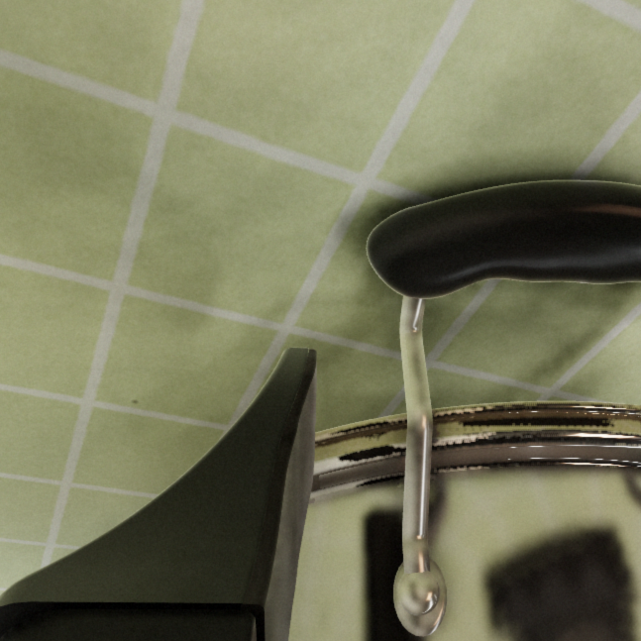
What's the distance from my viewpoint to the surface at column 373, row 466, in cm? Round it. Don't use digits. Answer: Thirteen centimetres.
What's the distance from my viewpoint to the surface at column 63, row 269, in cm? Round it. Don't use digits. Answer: Fourteen centimetres.
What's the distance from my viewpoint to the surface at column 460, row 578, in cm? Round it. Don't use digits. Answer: Twelve centimetres.
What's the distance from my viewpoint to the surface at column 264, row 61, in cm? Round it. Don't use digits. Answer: Ten centimetres.
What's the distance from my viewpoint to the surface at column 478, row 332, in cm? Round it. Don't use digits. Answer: Fifteen centimetres.
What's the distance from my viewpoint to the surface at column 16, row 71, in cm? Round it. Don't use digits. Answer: Ten centimetres.
